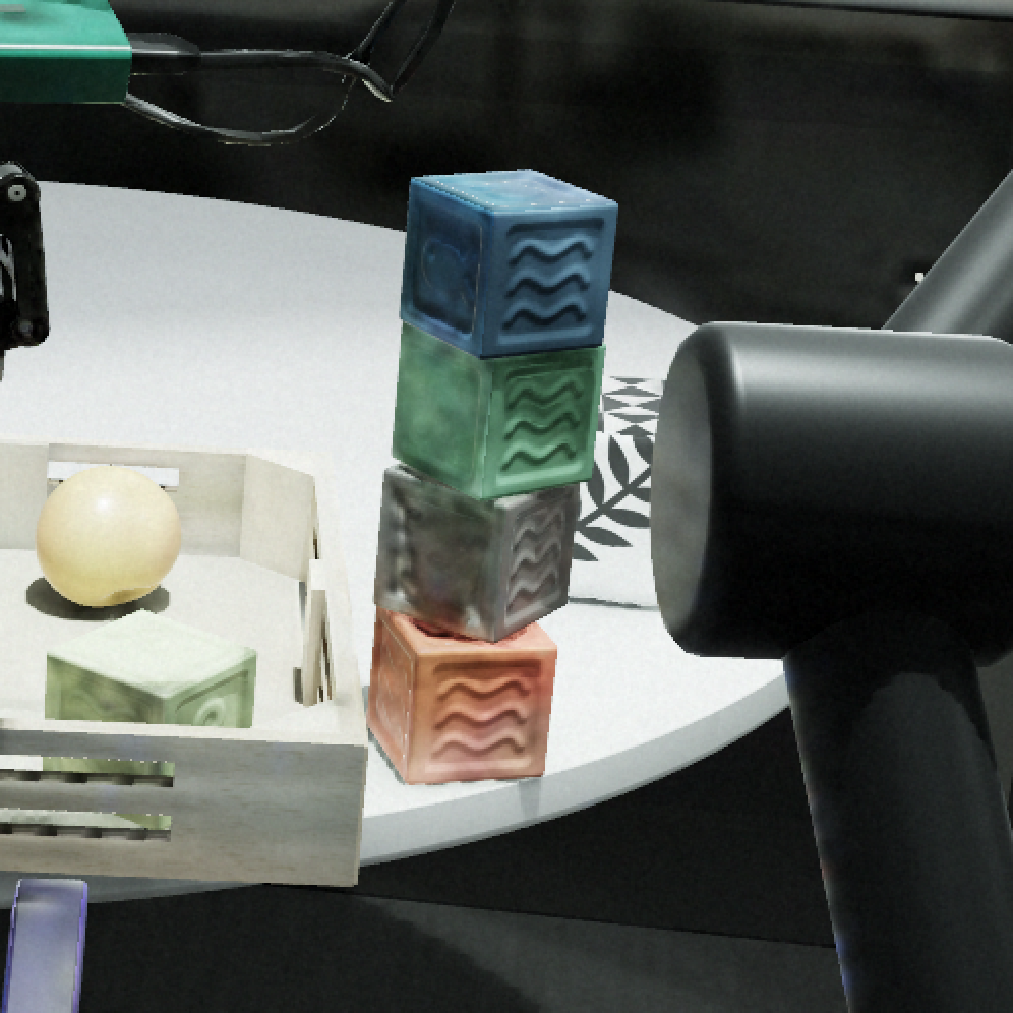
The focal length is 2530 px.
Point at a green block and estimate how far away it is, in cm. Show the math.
Location: (481, 415)
Edges: (394, 406), (597, 429)
Size in the image = sqrt((597 - 394)^2 + (429 - 406)^2) = 204 px
Real size ≈ 7.3 cm
Distance from the camera = focal length * real size / size in the image = 2530 * 7.3 / 204 = 90.5 cm
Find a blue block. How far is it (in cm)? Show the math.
Location: (483, 255)
Edges: (405, 256), (609, 273)
Size in the image = sqrt((609 - 405)^2 + (273 - 256)^2) = 205 px
Real size ≈ 7.2 cm
Distance from the camera = focal length * real size / size in the image = 2530 * 7.2 / 205 = 88.9 cm
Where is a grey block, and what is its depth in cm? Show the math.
Location: (440, 538)
Edges: (378, 544), (571, 569)
Size in the image = sqrt((571 - 378)^2 + (569 - 544)^2) = 195 px
Real size ≈ 7.3 cm
Distance from the camera = focal length * real size / size in the image = 2530 * 7.3 / 195 = 94.7 cm
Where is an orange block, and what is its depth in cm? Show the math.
Location: (446, 702)
Edges: (451, 782), (465, 637)
Size in the image = sqrt((465 - 451)^2 + (782 - 637)^2) = 146 px
Real size ≈ 5.4 cm
Distance from the camera = focal length * real size / size in the image = 2530 * 5.4 / 146 = 93.6 cm
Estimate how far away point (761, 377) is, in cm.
31.5
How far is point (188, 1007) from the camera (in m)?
2.084
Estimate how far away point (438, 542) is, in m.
0.909
